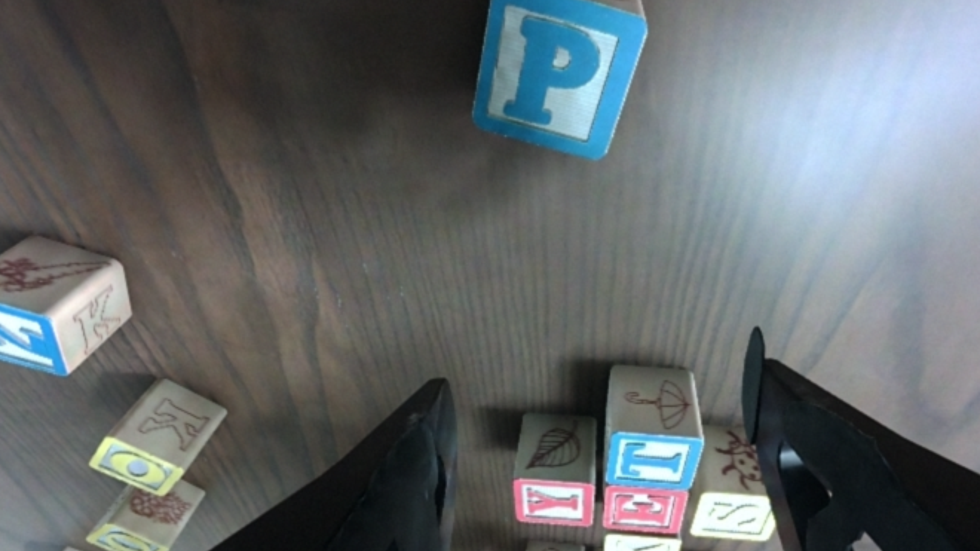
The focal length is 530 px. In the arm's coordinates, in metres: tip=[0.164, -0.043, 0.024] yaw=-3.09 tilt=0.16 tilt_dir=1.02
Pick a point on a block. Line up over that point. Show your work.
Block: at (170, 435)
Going straight down, the gripper lands at: (605, 204)
Offset right in the image ≈ -0.173 m
Offset up in the image ≈ -0.090 m
Image right, in the arm's axes = (cos(yaw), sin(yaw)) = (cos(-3.09), sin(-3.09)) = (-0.999, -0.052)
Image up, in the arm's axes = (-sin(yaw), cos(yaw)) = (0.052, -0.999)
Move = offset right × image right + offset up × image up = -0.173 × (-0.999, -0.052) + (-0.090) × (0.052, -0.999) = (0.168, 0.099) m
Goal = tip + move = (0.164, -0.043) + (0.168, 0.099) = (0.332, 0.056) m
Length of the move = √(0.168² + 0.099²) = 0.195 m
Lined up to begin with (within 0.02 m)? 0.195 ≥ 0.02, so no
